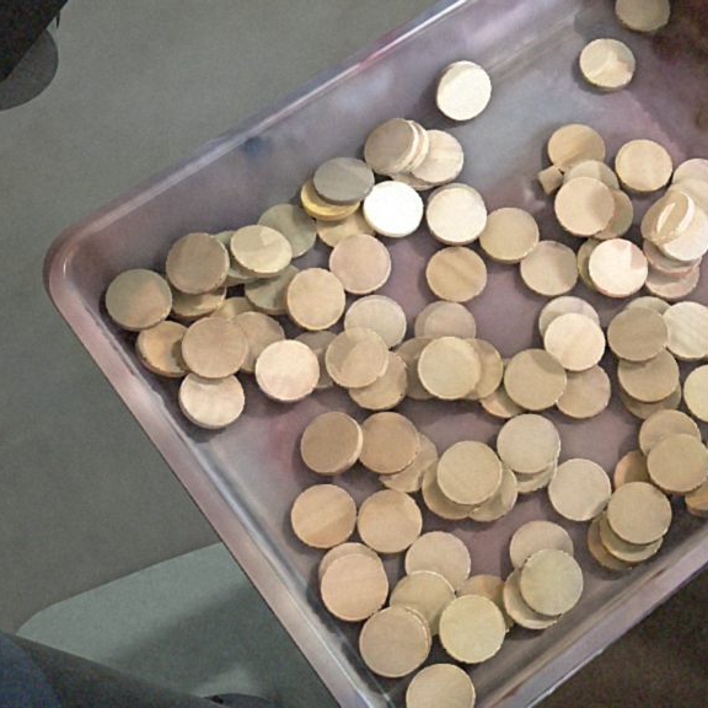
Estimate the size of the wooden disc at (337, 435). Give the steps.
Physical size ≈ 3.5 cm
Edge pixels: (312, 469), (351, 417)
Size in pixels = sqrt((351 - 312)^2 + (469 - 417)^2) = 65 px
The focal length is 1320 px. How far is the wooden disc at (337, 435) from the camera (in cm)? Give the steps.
Depth = focal length * physical size / size in pixels = 1320 * 3.5 / 65 = 71.1 cm
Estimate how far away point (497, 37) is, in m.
0.793
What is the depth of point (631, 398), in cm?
74.1
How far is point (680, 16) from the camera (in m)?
0.836
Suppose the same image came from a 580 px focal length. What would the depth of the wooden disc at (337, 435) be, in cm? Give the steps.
Depth = focal length * physical size / size in pixels = 580 * 3.5 / 65 = 31.2 cm
